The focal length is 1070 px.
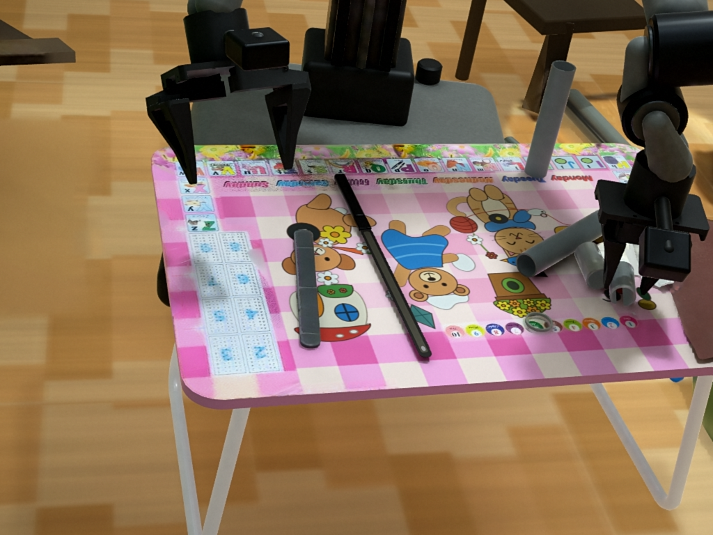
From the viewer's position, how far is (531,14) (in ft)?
6.015

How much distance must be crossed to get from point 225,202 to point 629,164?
513 millimetres

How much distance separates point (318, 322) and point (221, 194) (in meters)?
0.232

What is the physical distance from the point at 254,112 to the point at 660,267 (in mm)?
762

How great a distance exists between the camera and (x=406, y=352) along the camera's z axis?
983mm

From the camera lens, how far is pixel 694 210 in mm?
1026

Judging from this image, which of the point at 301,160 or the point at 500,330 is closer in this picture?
the point at 500,330

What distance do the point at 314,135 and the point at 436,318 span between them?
0.548 meters

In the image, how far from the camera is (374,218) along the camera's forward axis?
1153 millimetres

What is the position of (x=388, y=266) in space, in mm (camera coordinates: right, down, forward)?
(33, -1, 1076)

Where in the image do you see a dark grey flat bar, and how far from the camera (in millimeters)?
(307, 277), 1047 millimeters

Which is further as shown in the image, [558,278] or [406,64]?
[406,64]

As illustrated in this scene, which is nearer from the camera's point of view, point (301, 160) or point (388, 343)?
point (388, 343)

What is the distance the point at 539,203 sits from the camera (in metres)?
1.220

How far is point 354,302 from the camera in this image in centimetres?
103.2

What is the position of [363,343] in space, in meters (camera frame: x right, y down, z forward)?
(0.006, 0.070, 0.987)

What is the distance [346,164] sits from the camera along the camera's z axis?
1.234 m

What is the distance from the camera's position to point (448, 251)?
3.677 feet
